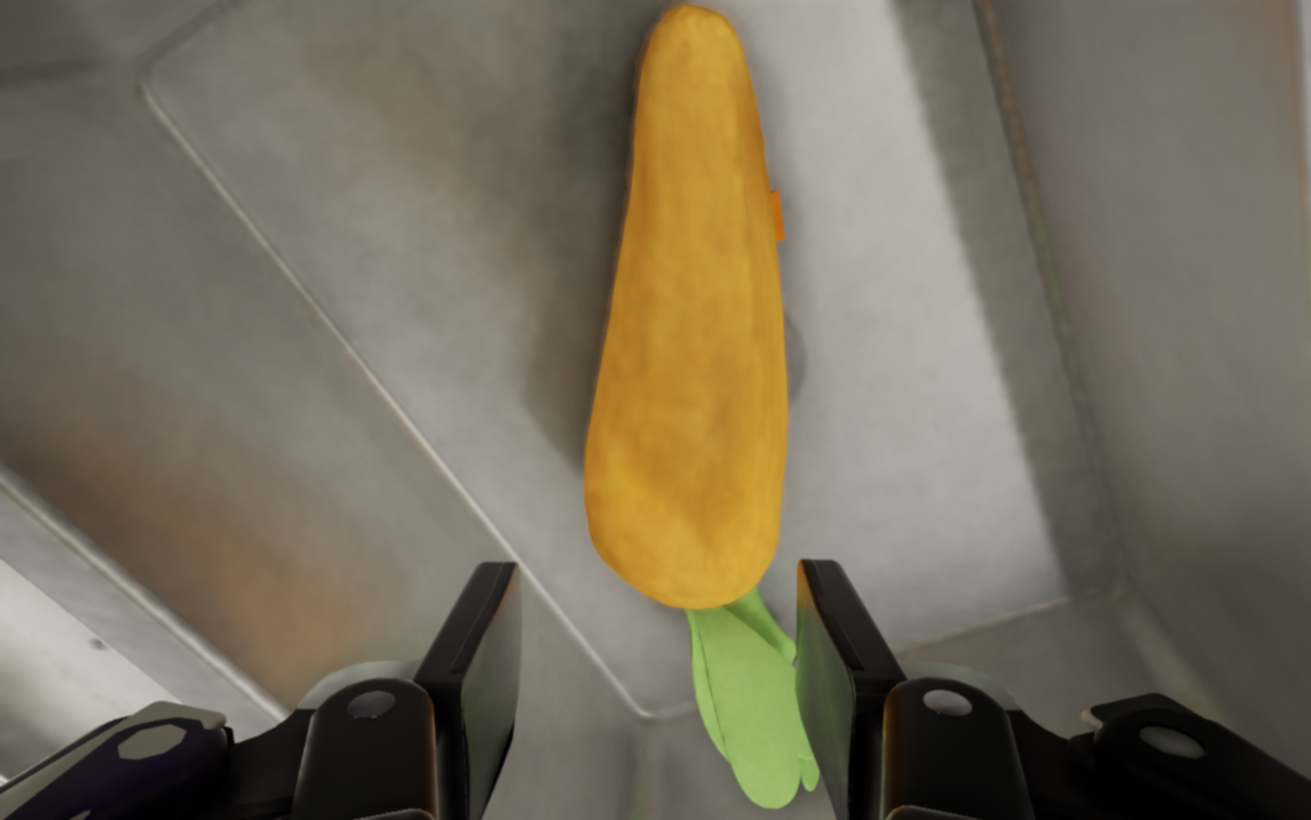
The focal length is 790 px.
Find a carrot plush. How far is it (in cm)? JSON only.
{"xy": [723, 447], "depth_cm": 13.9}
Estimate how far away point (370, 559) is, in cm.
16.1
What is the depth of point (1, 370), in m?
0.110
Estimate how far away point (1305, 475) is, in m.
0.103
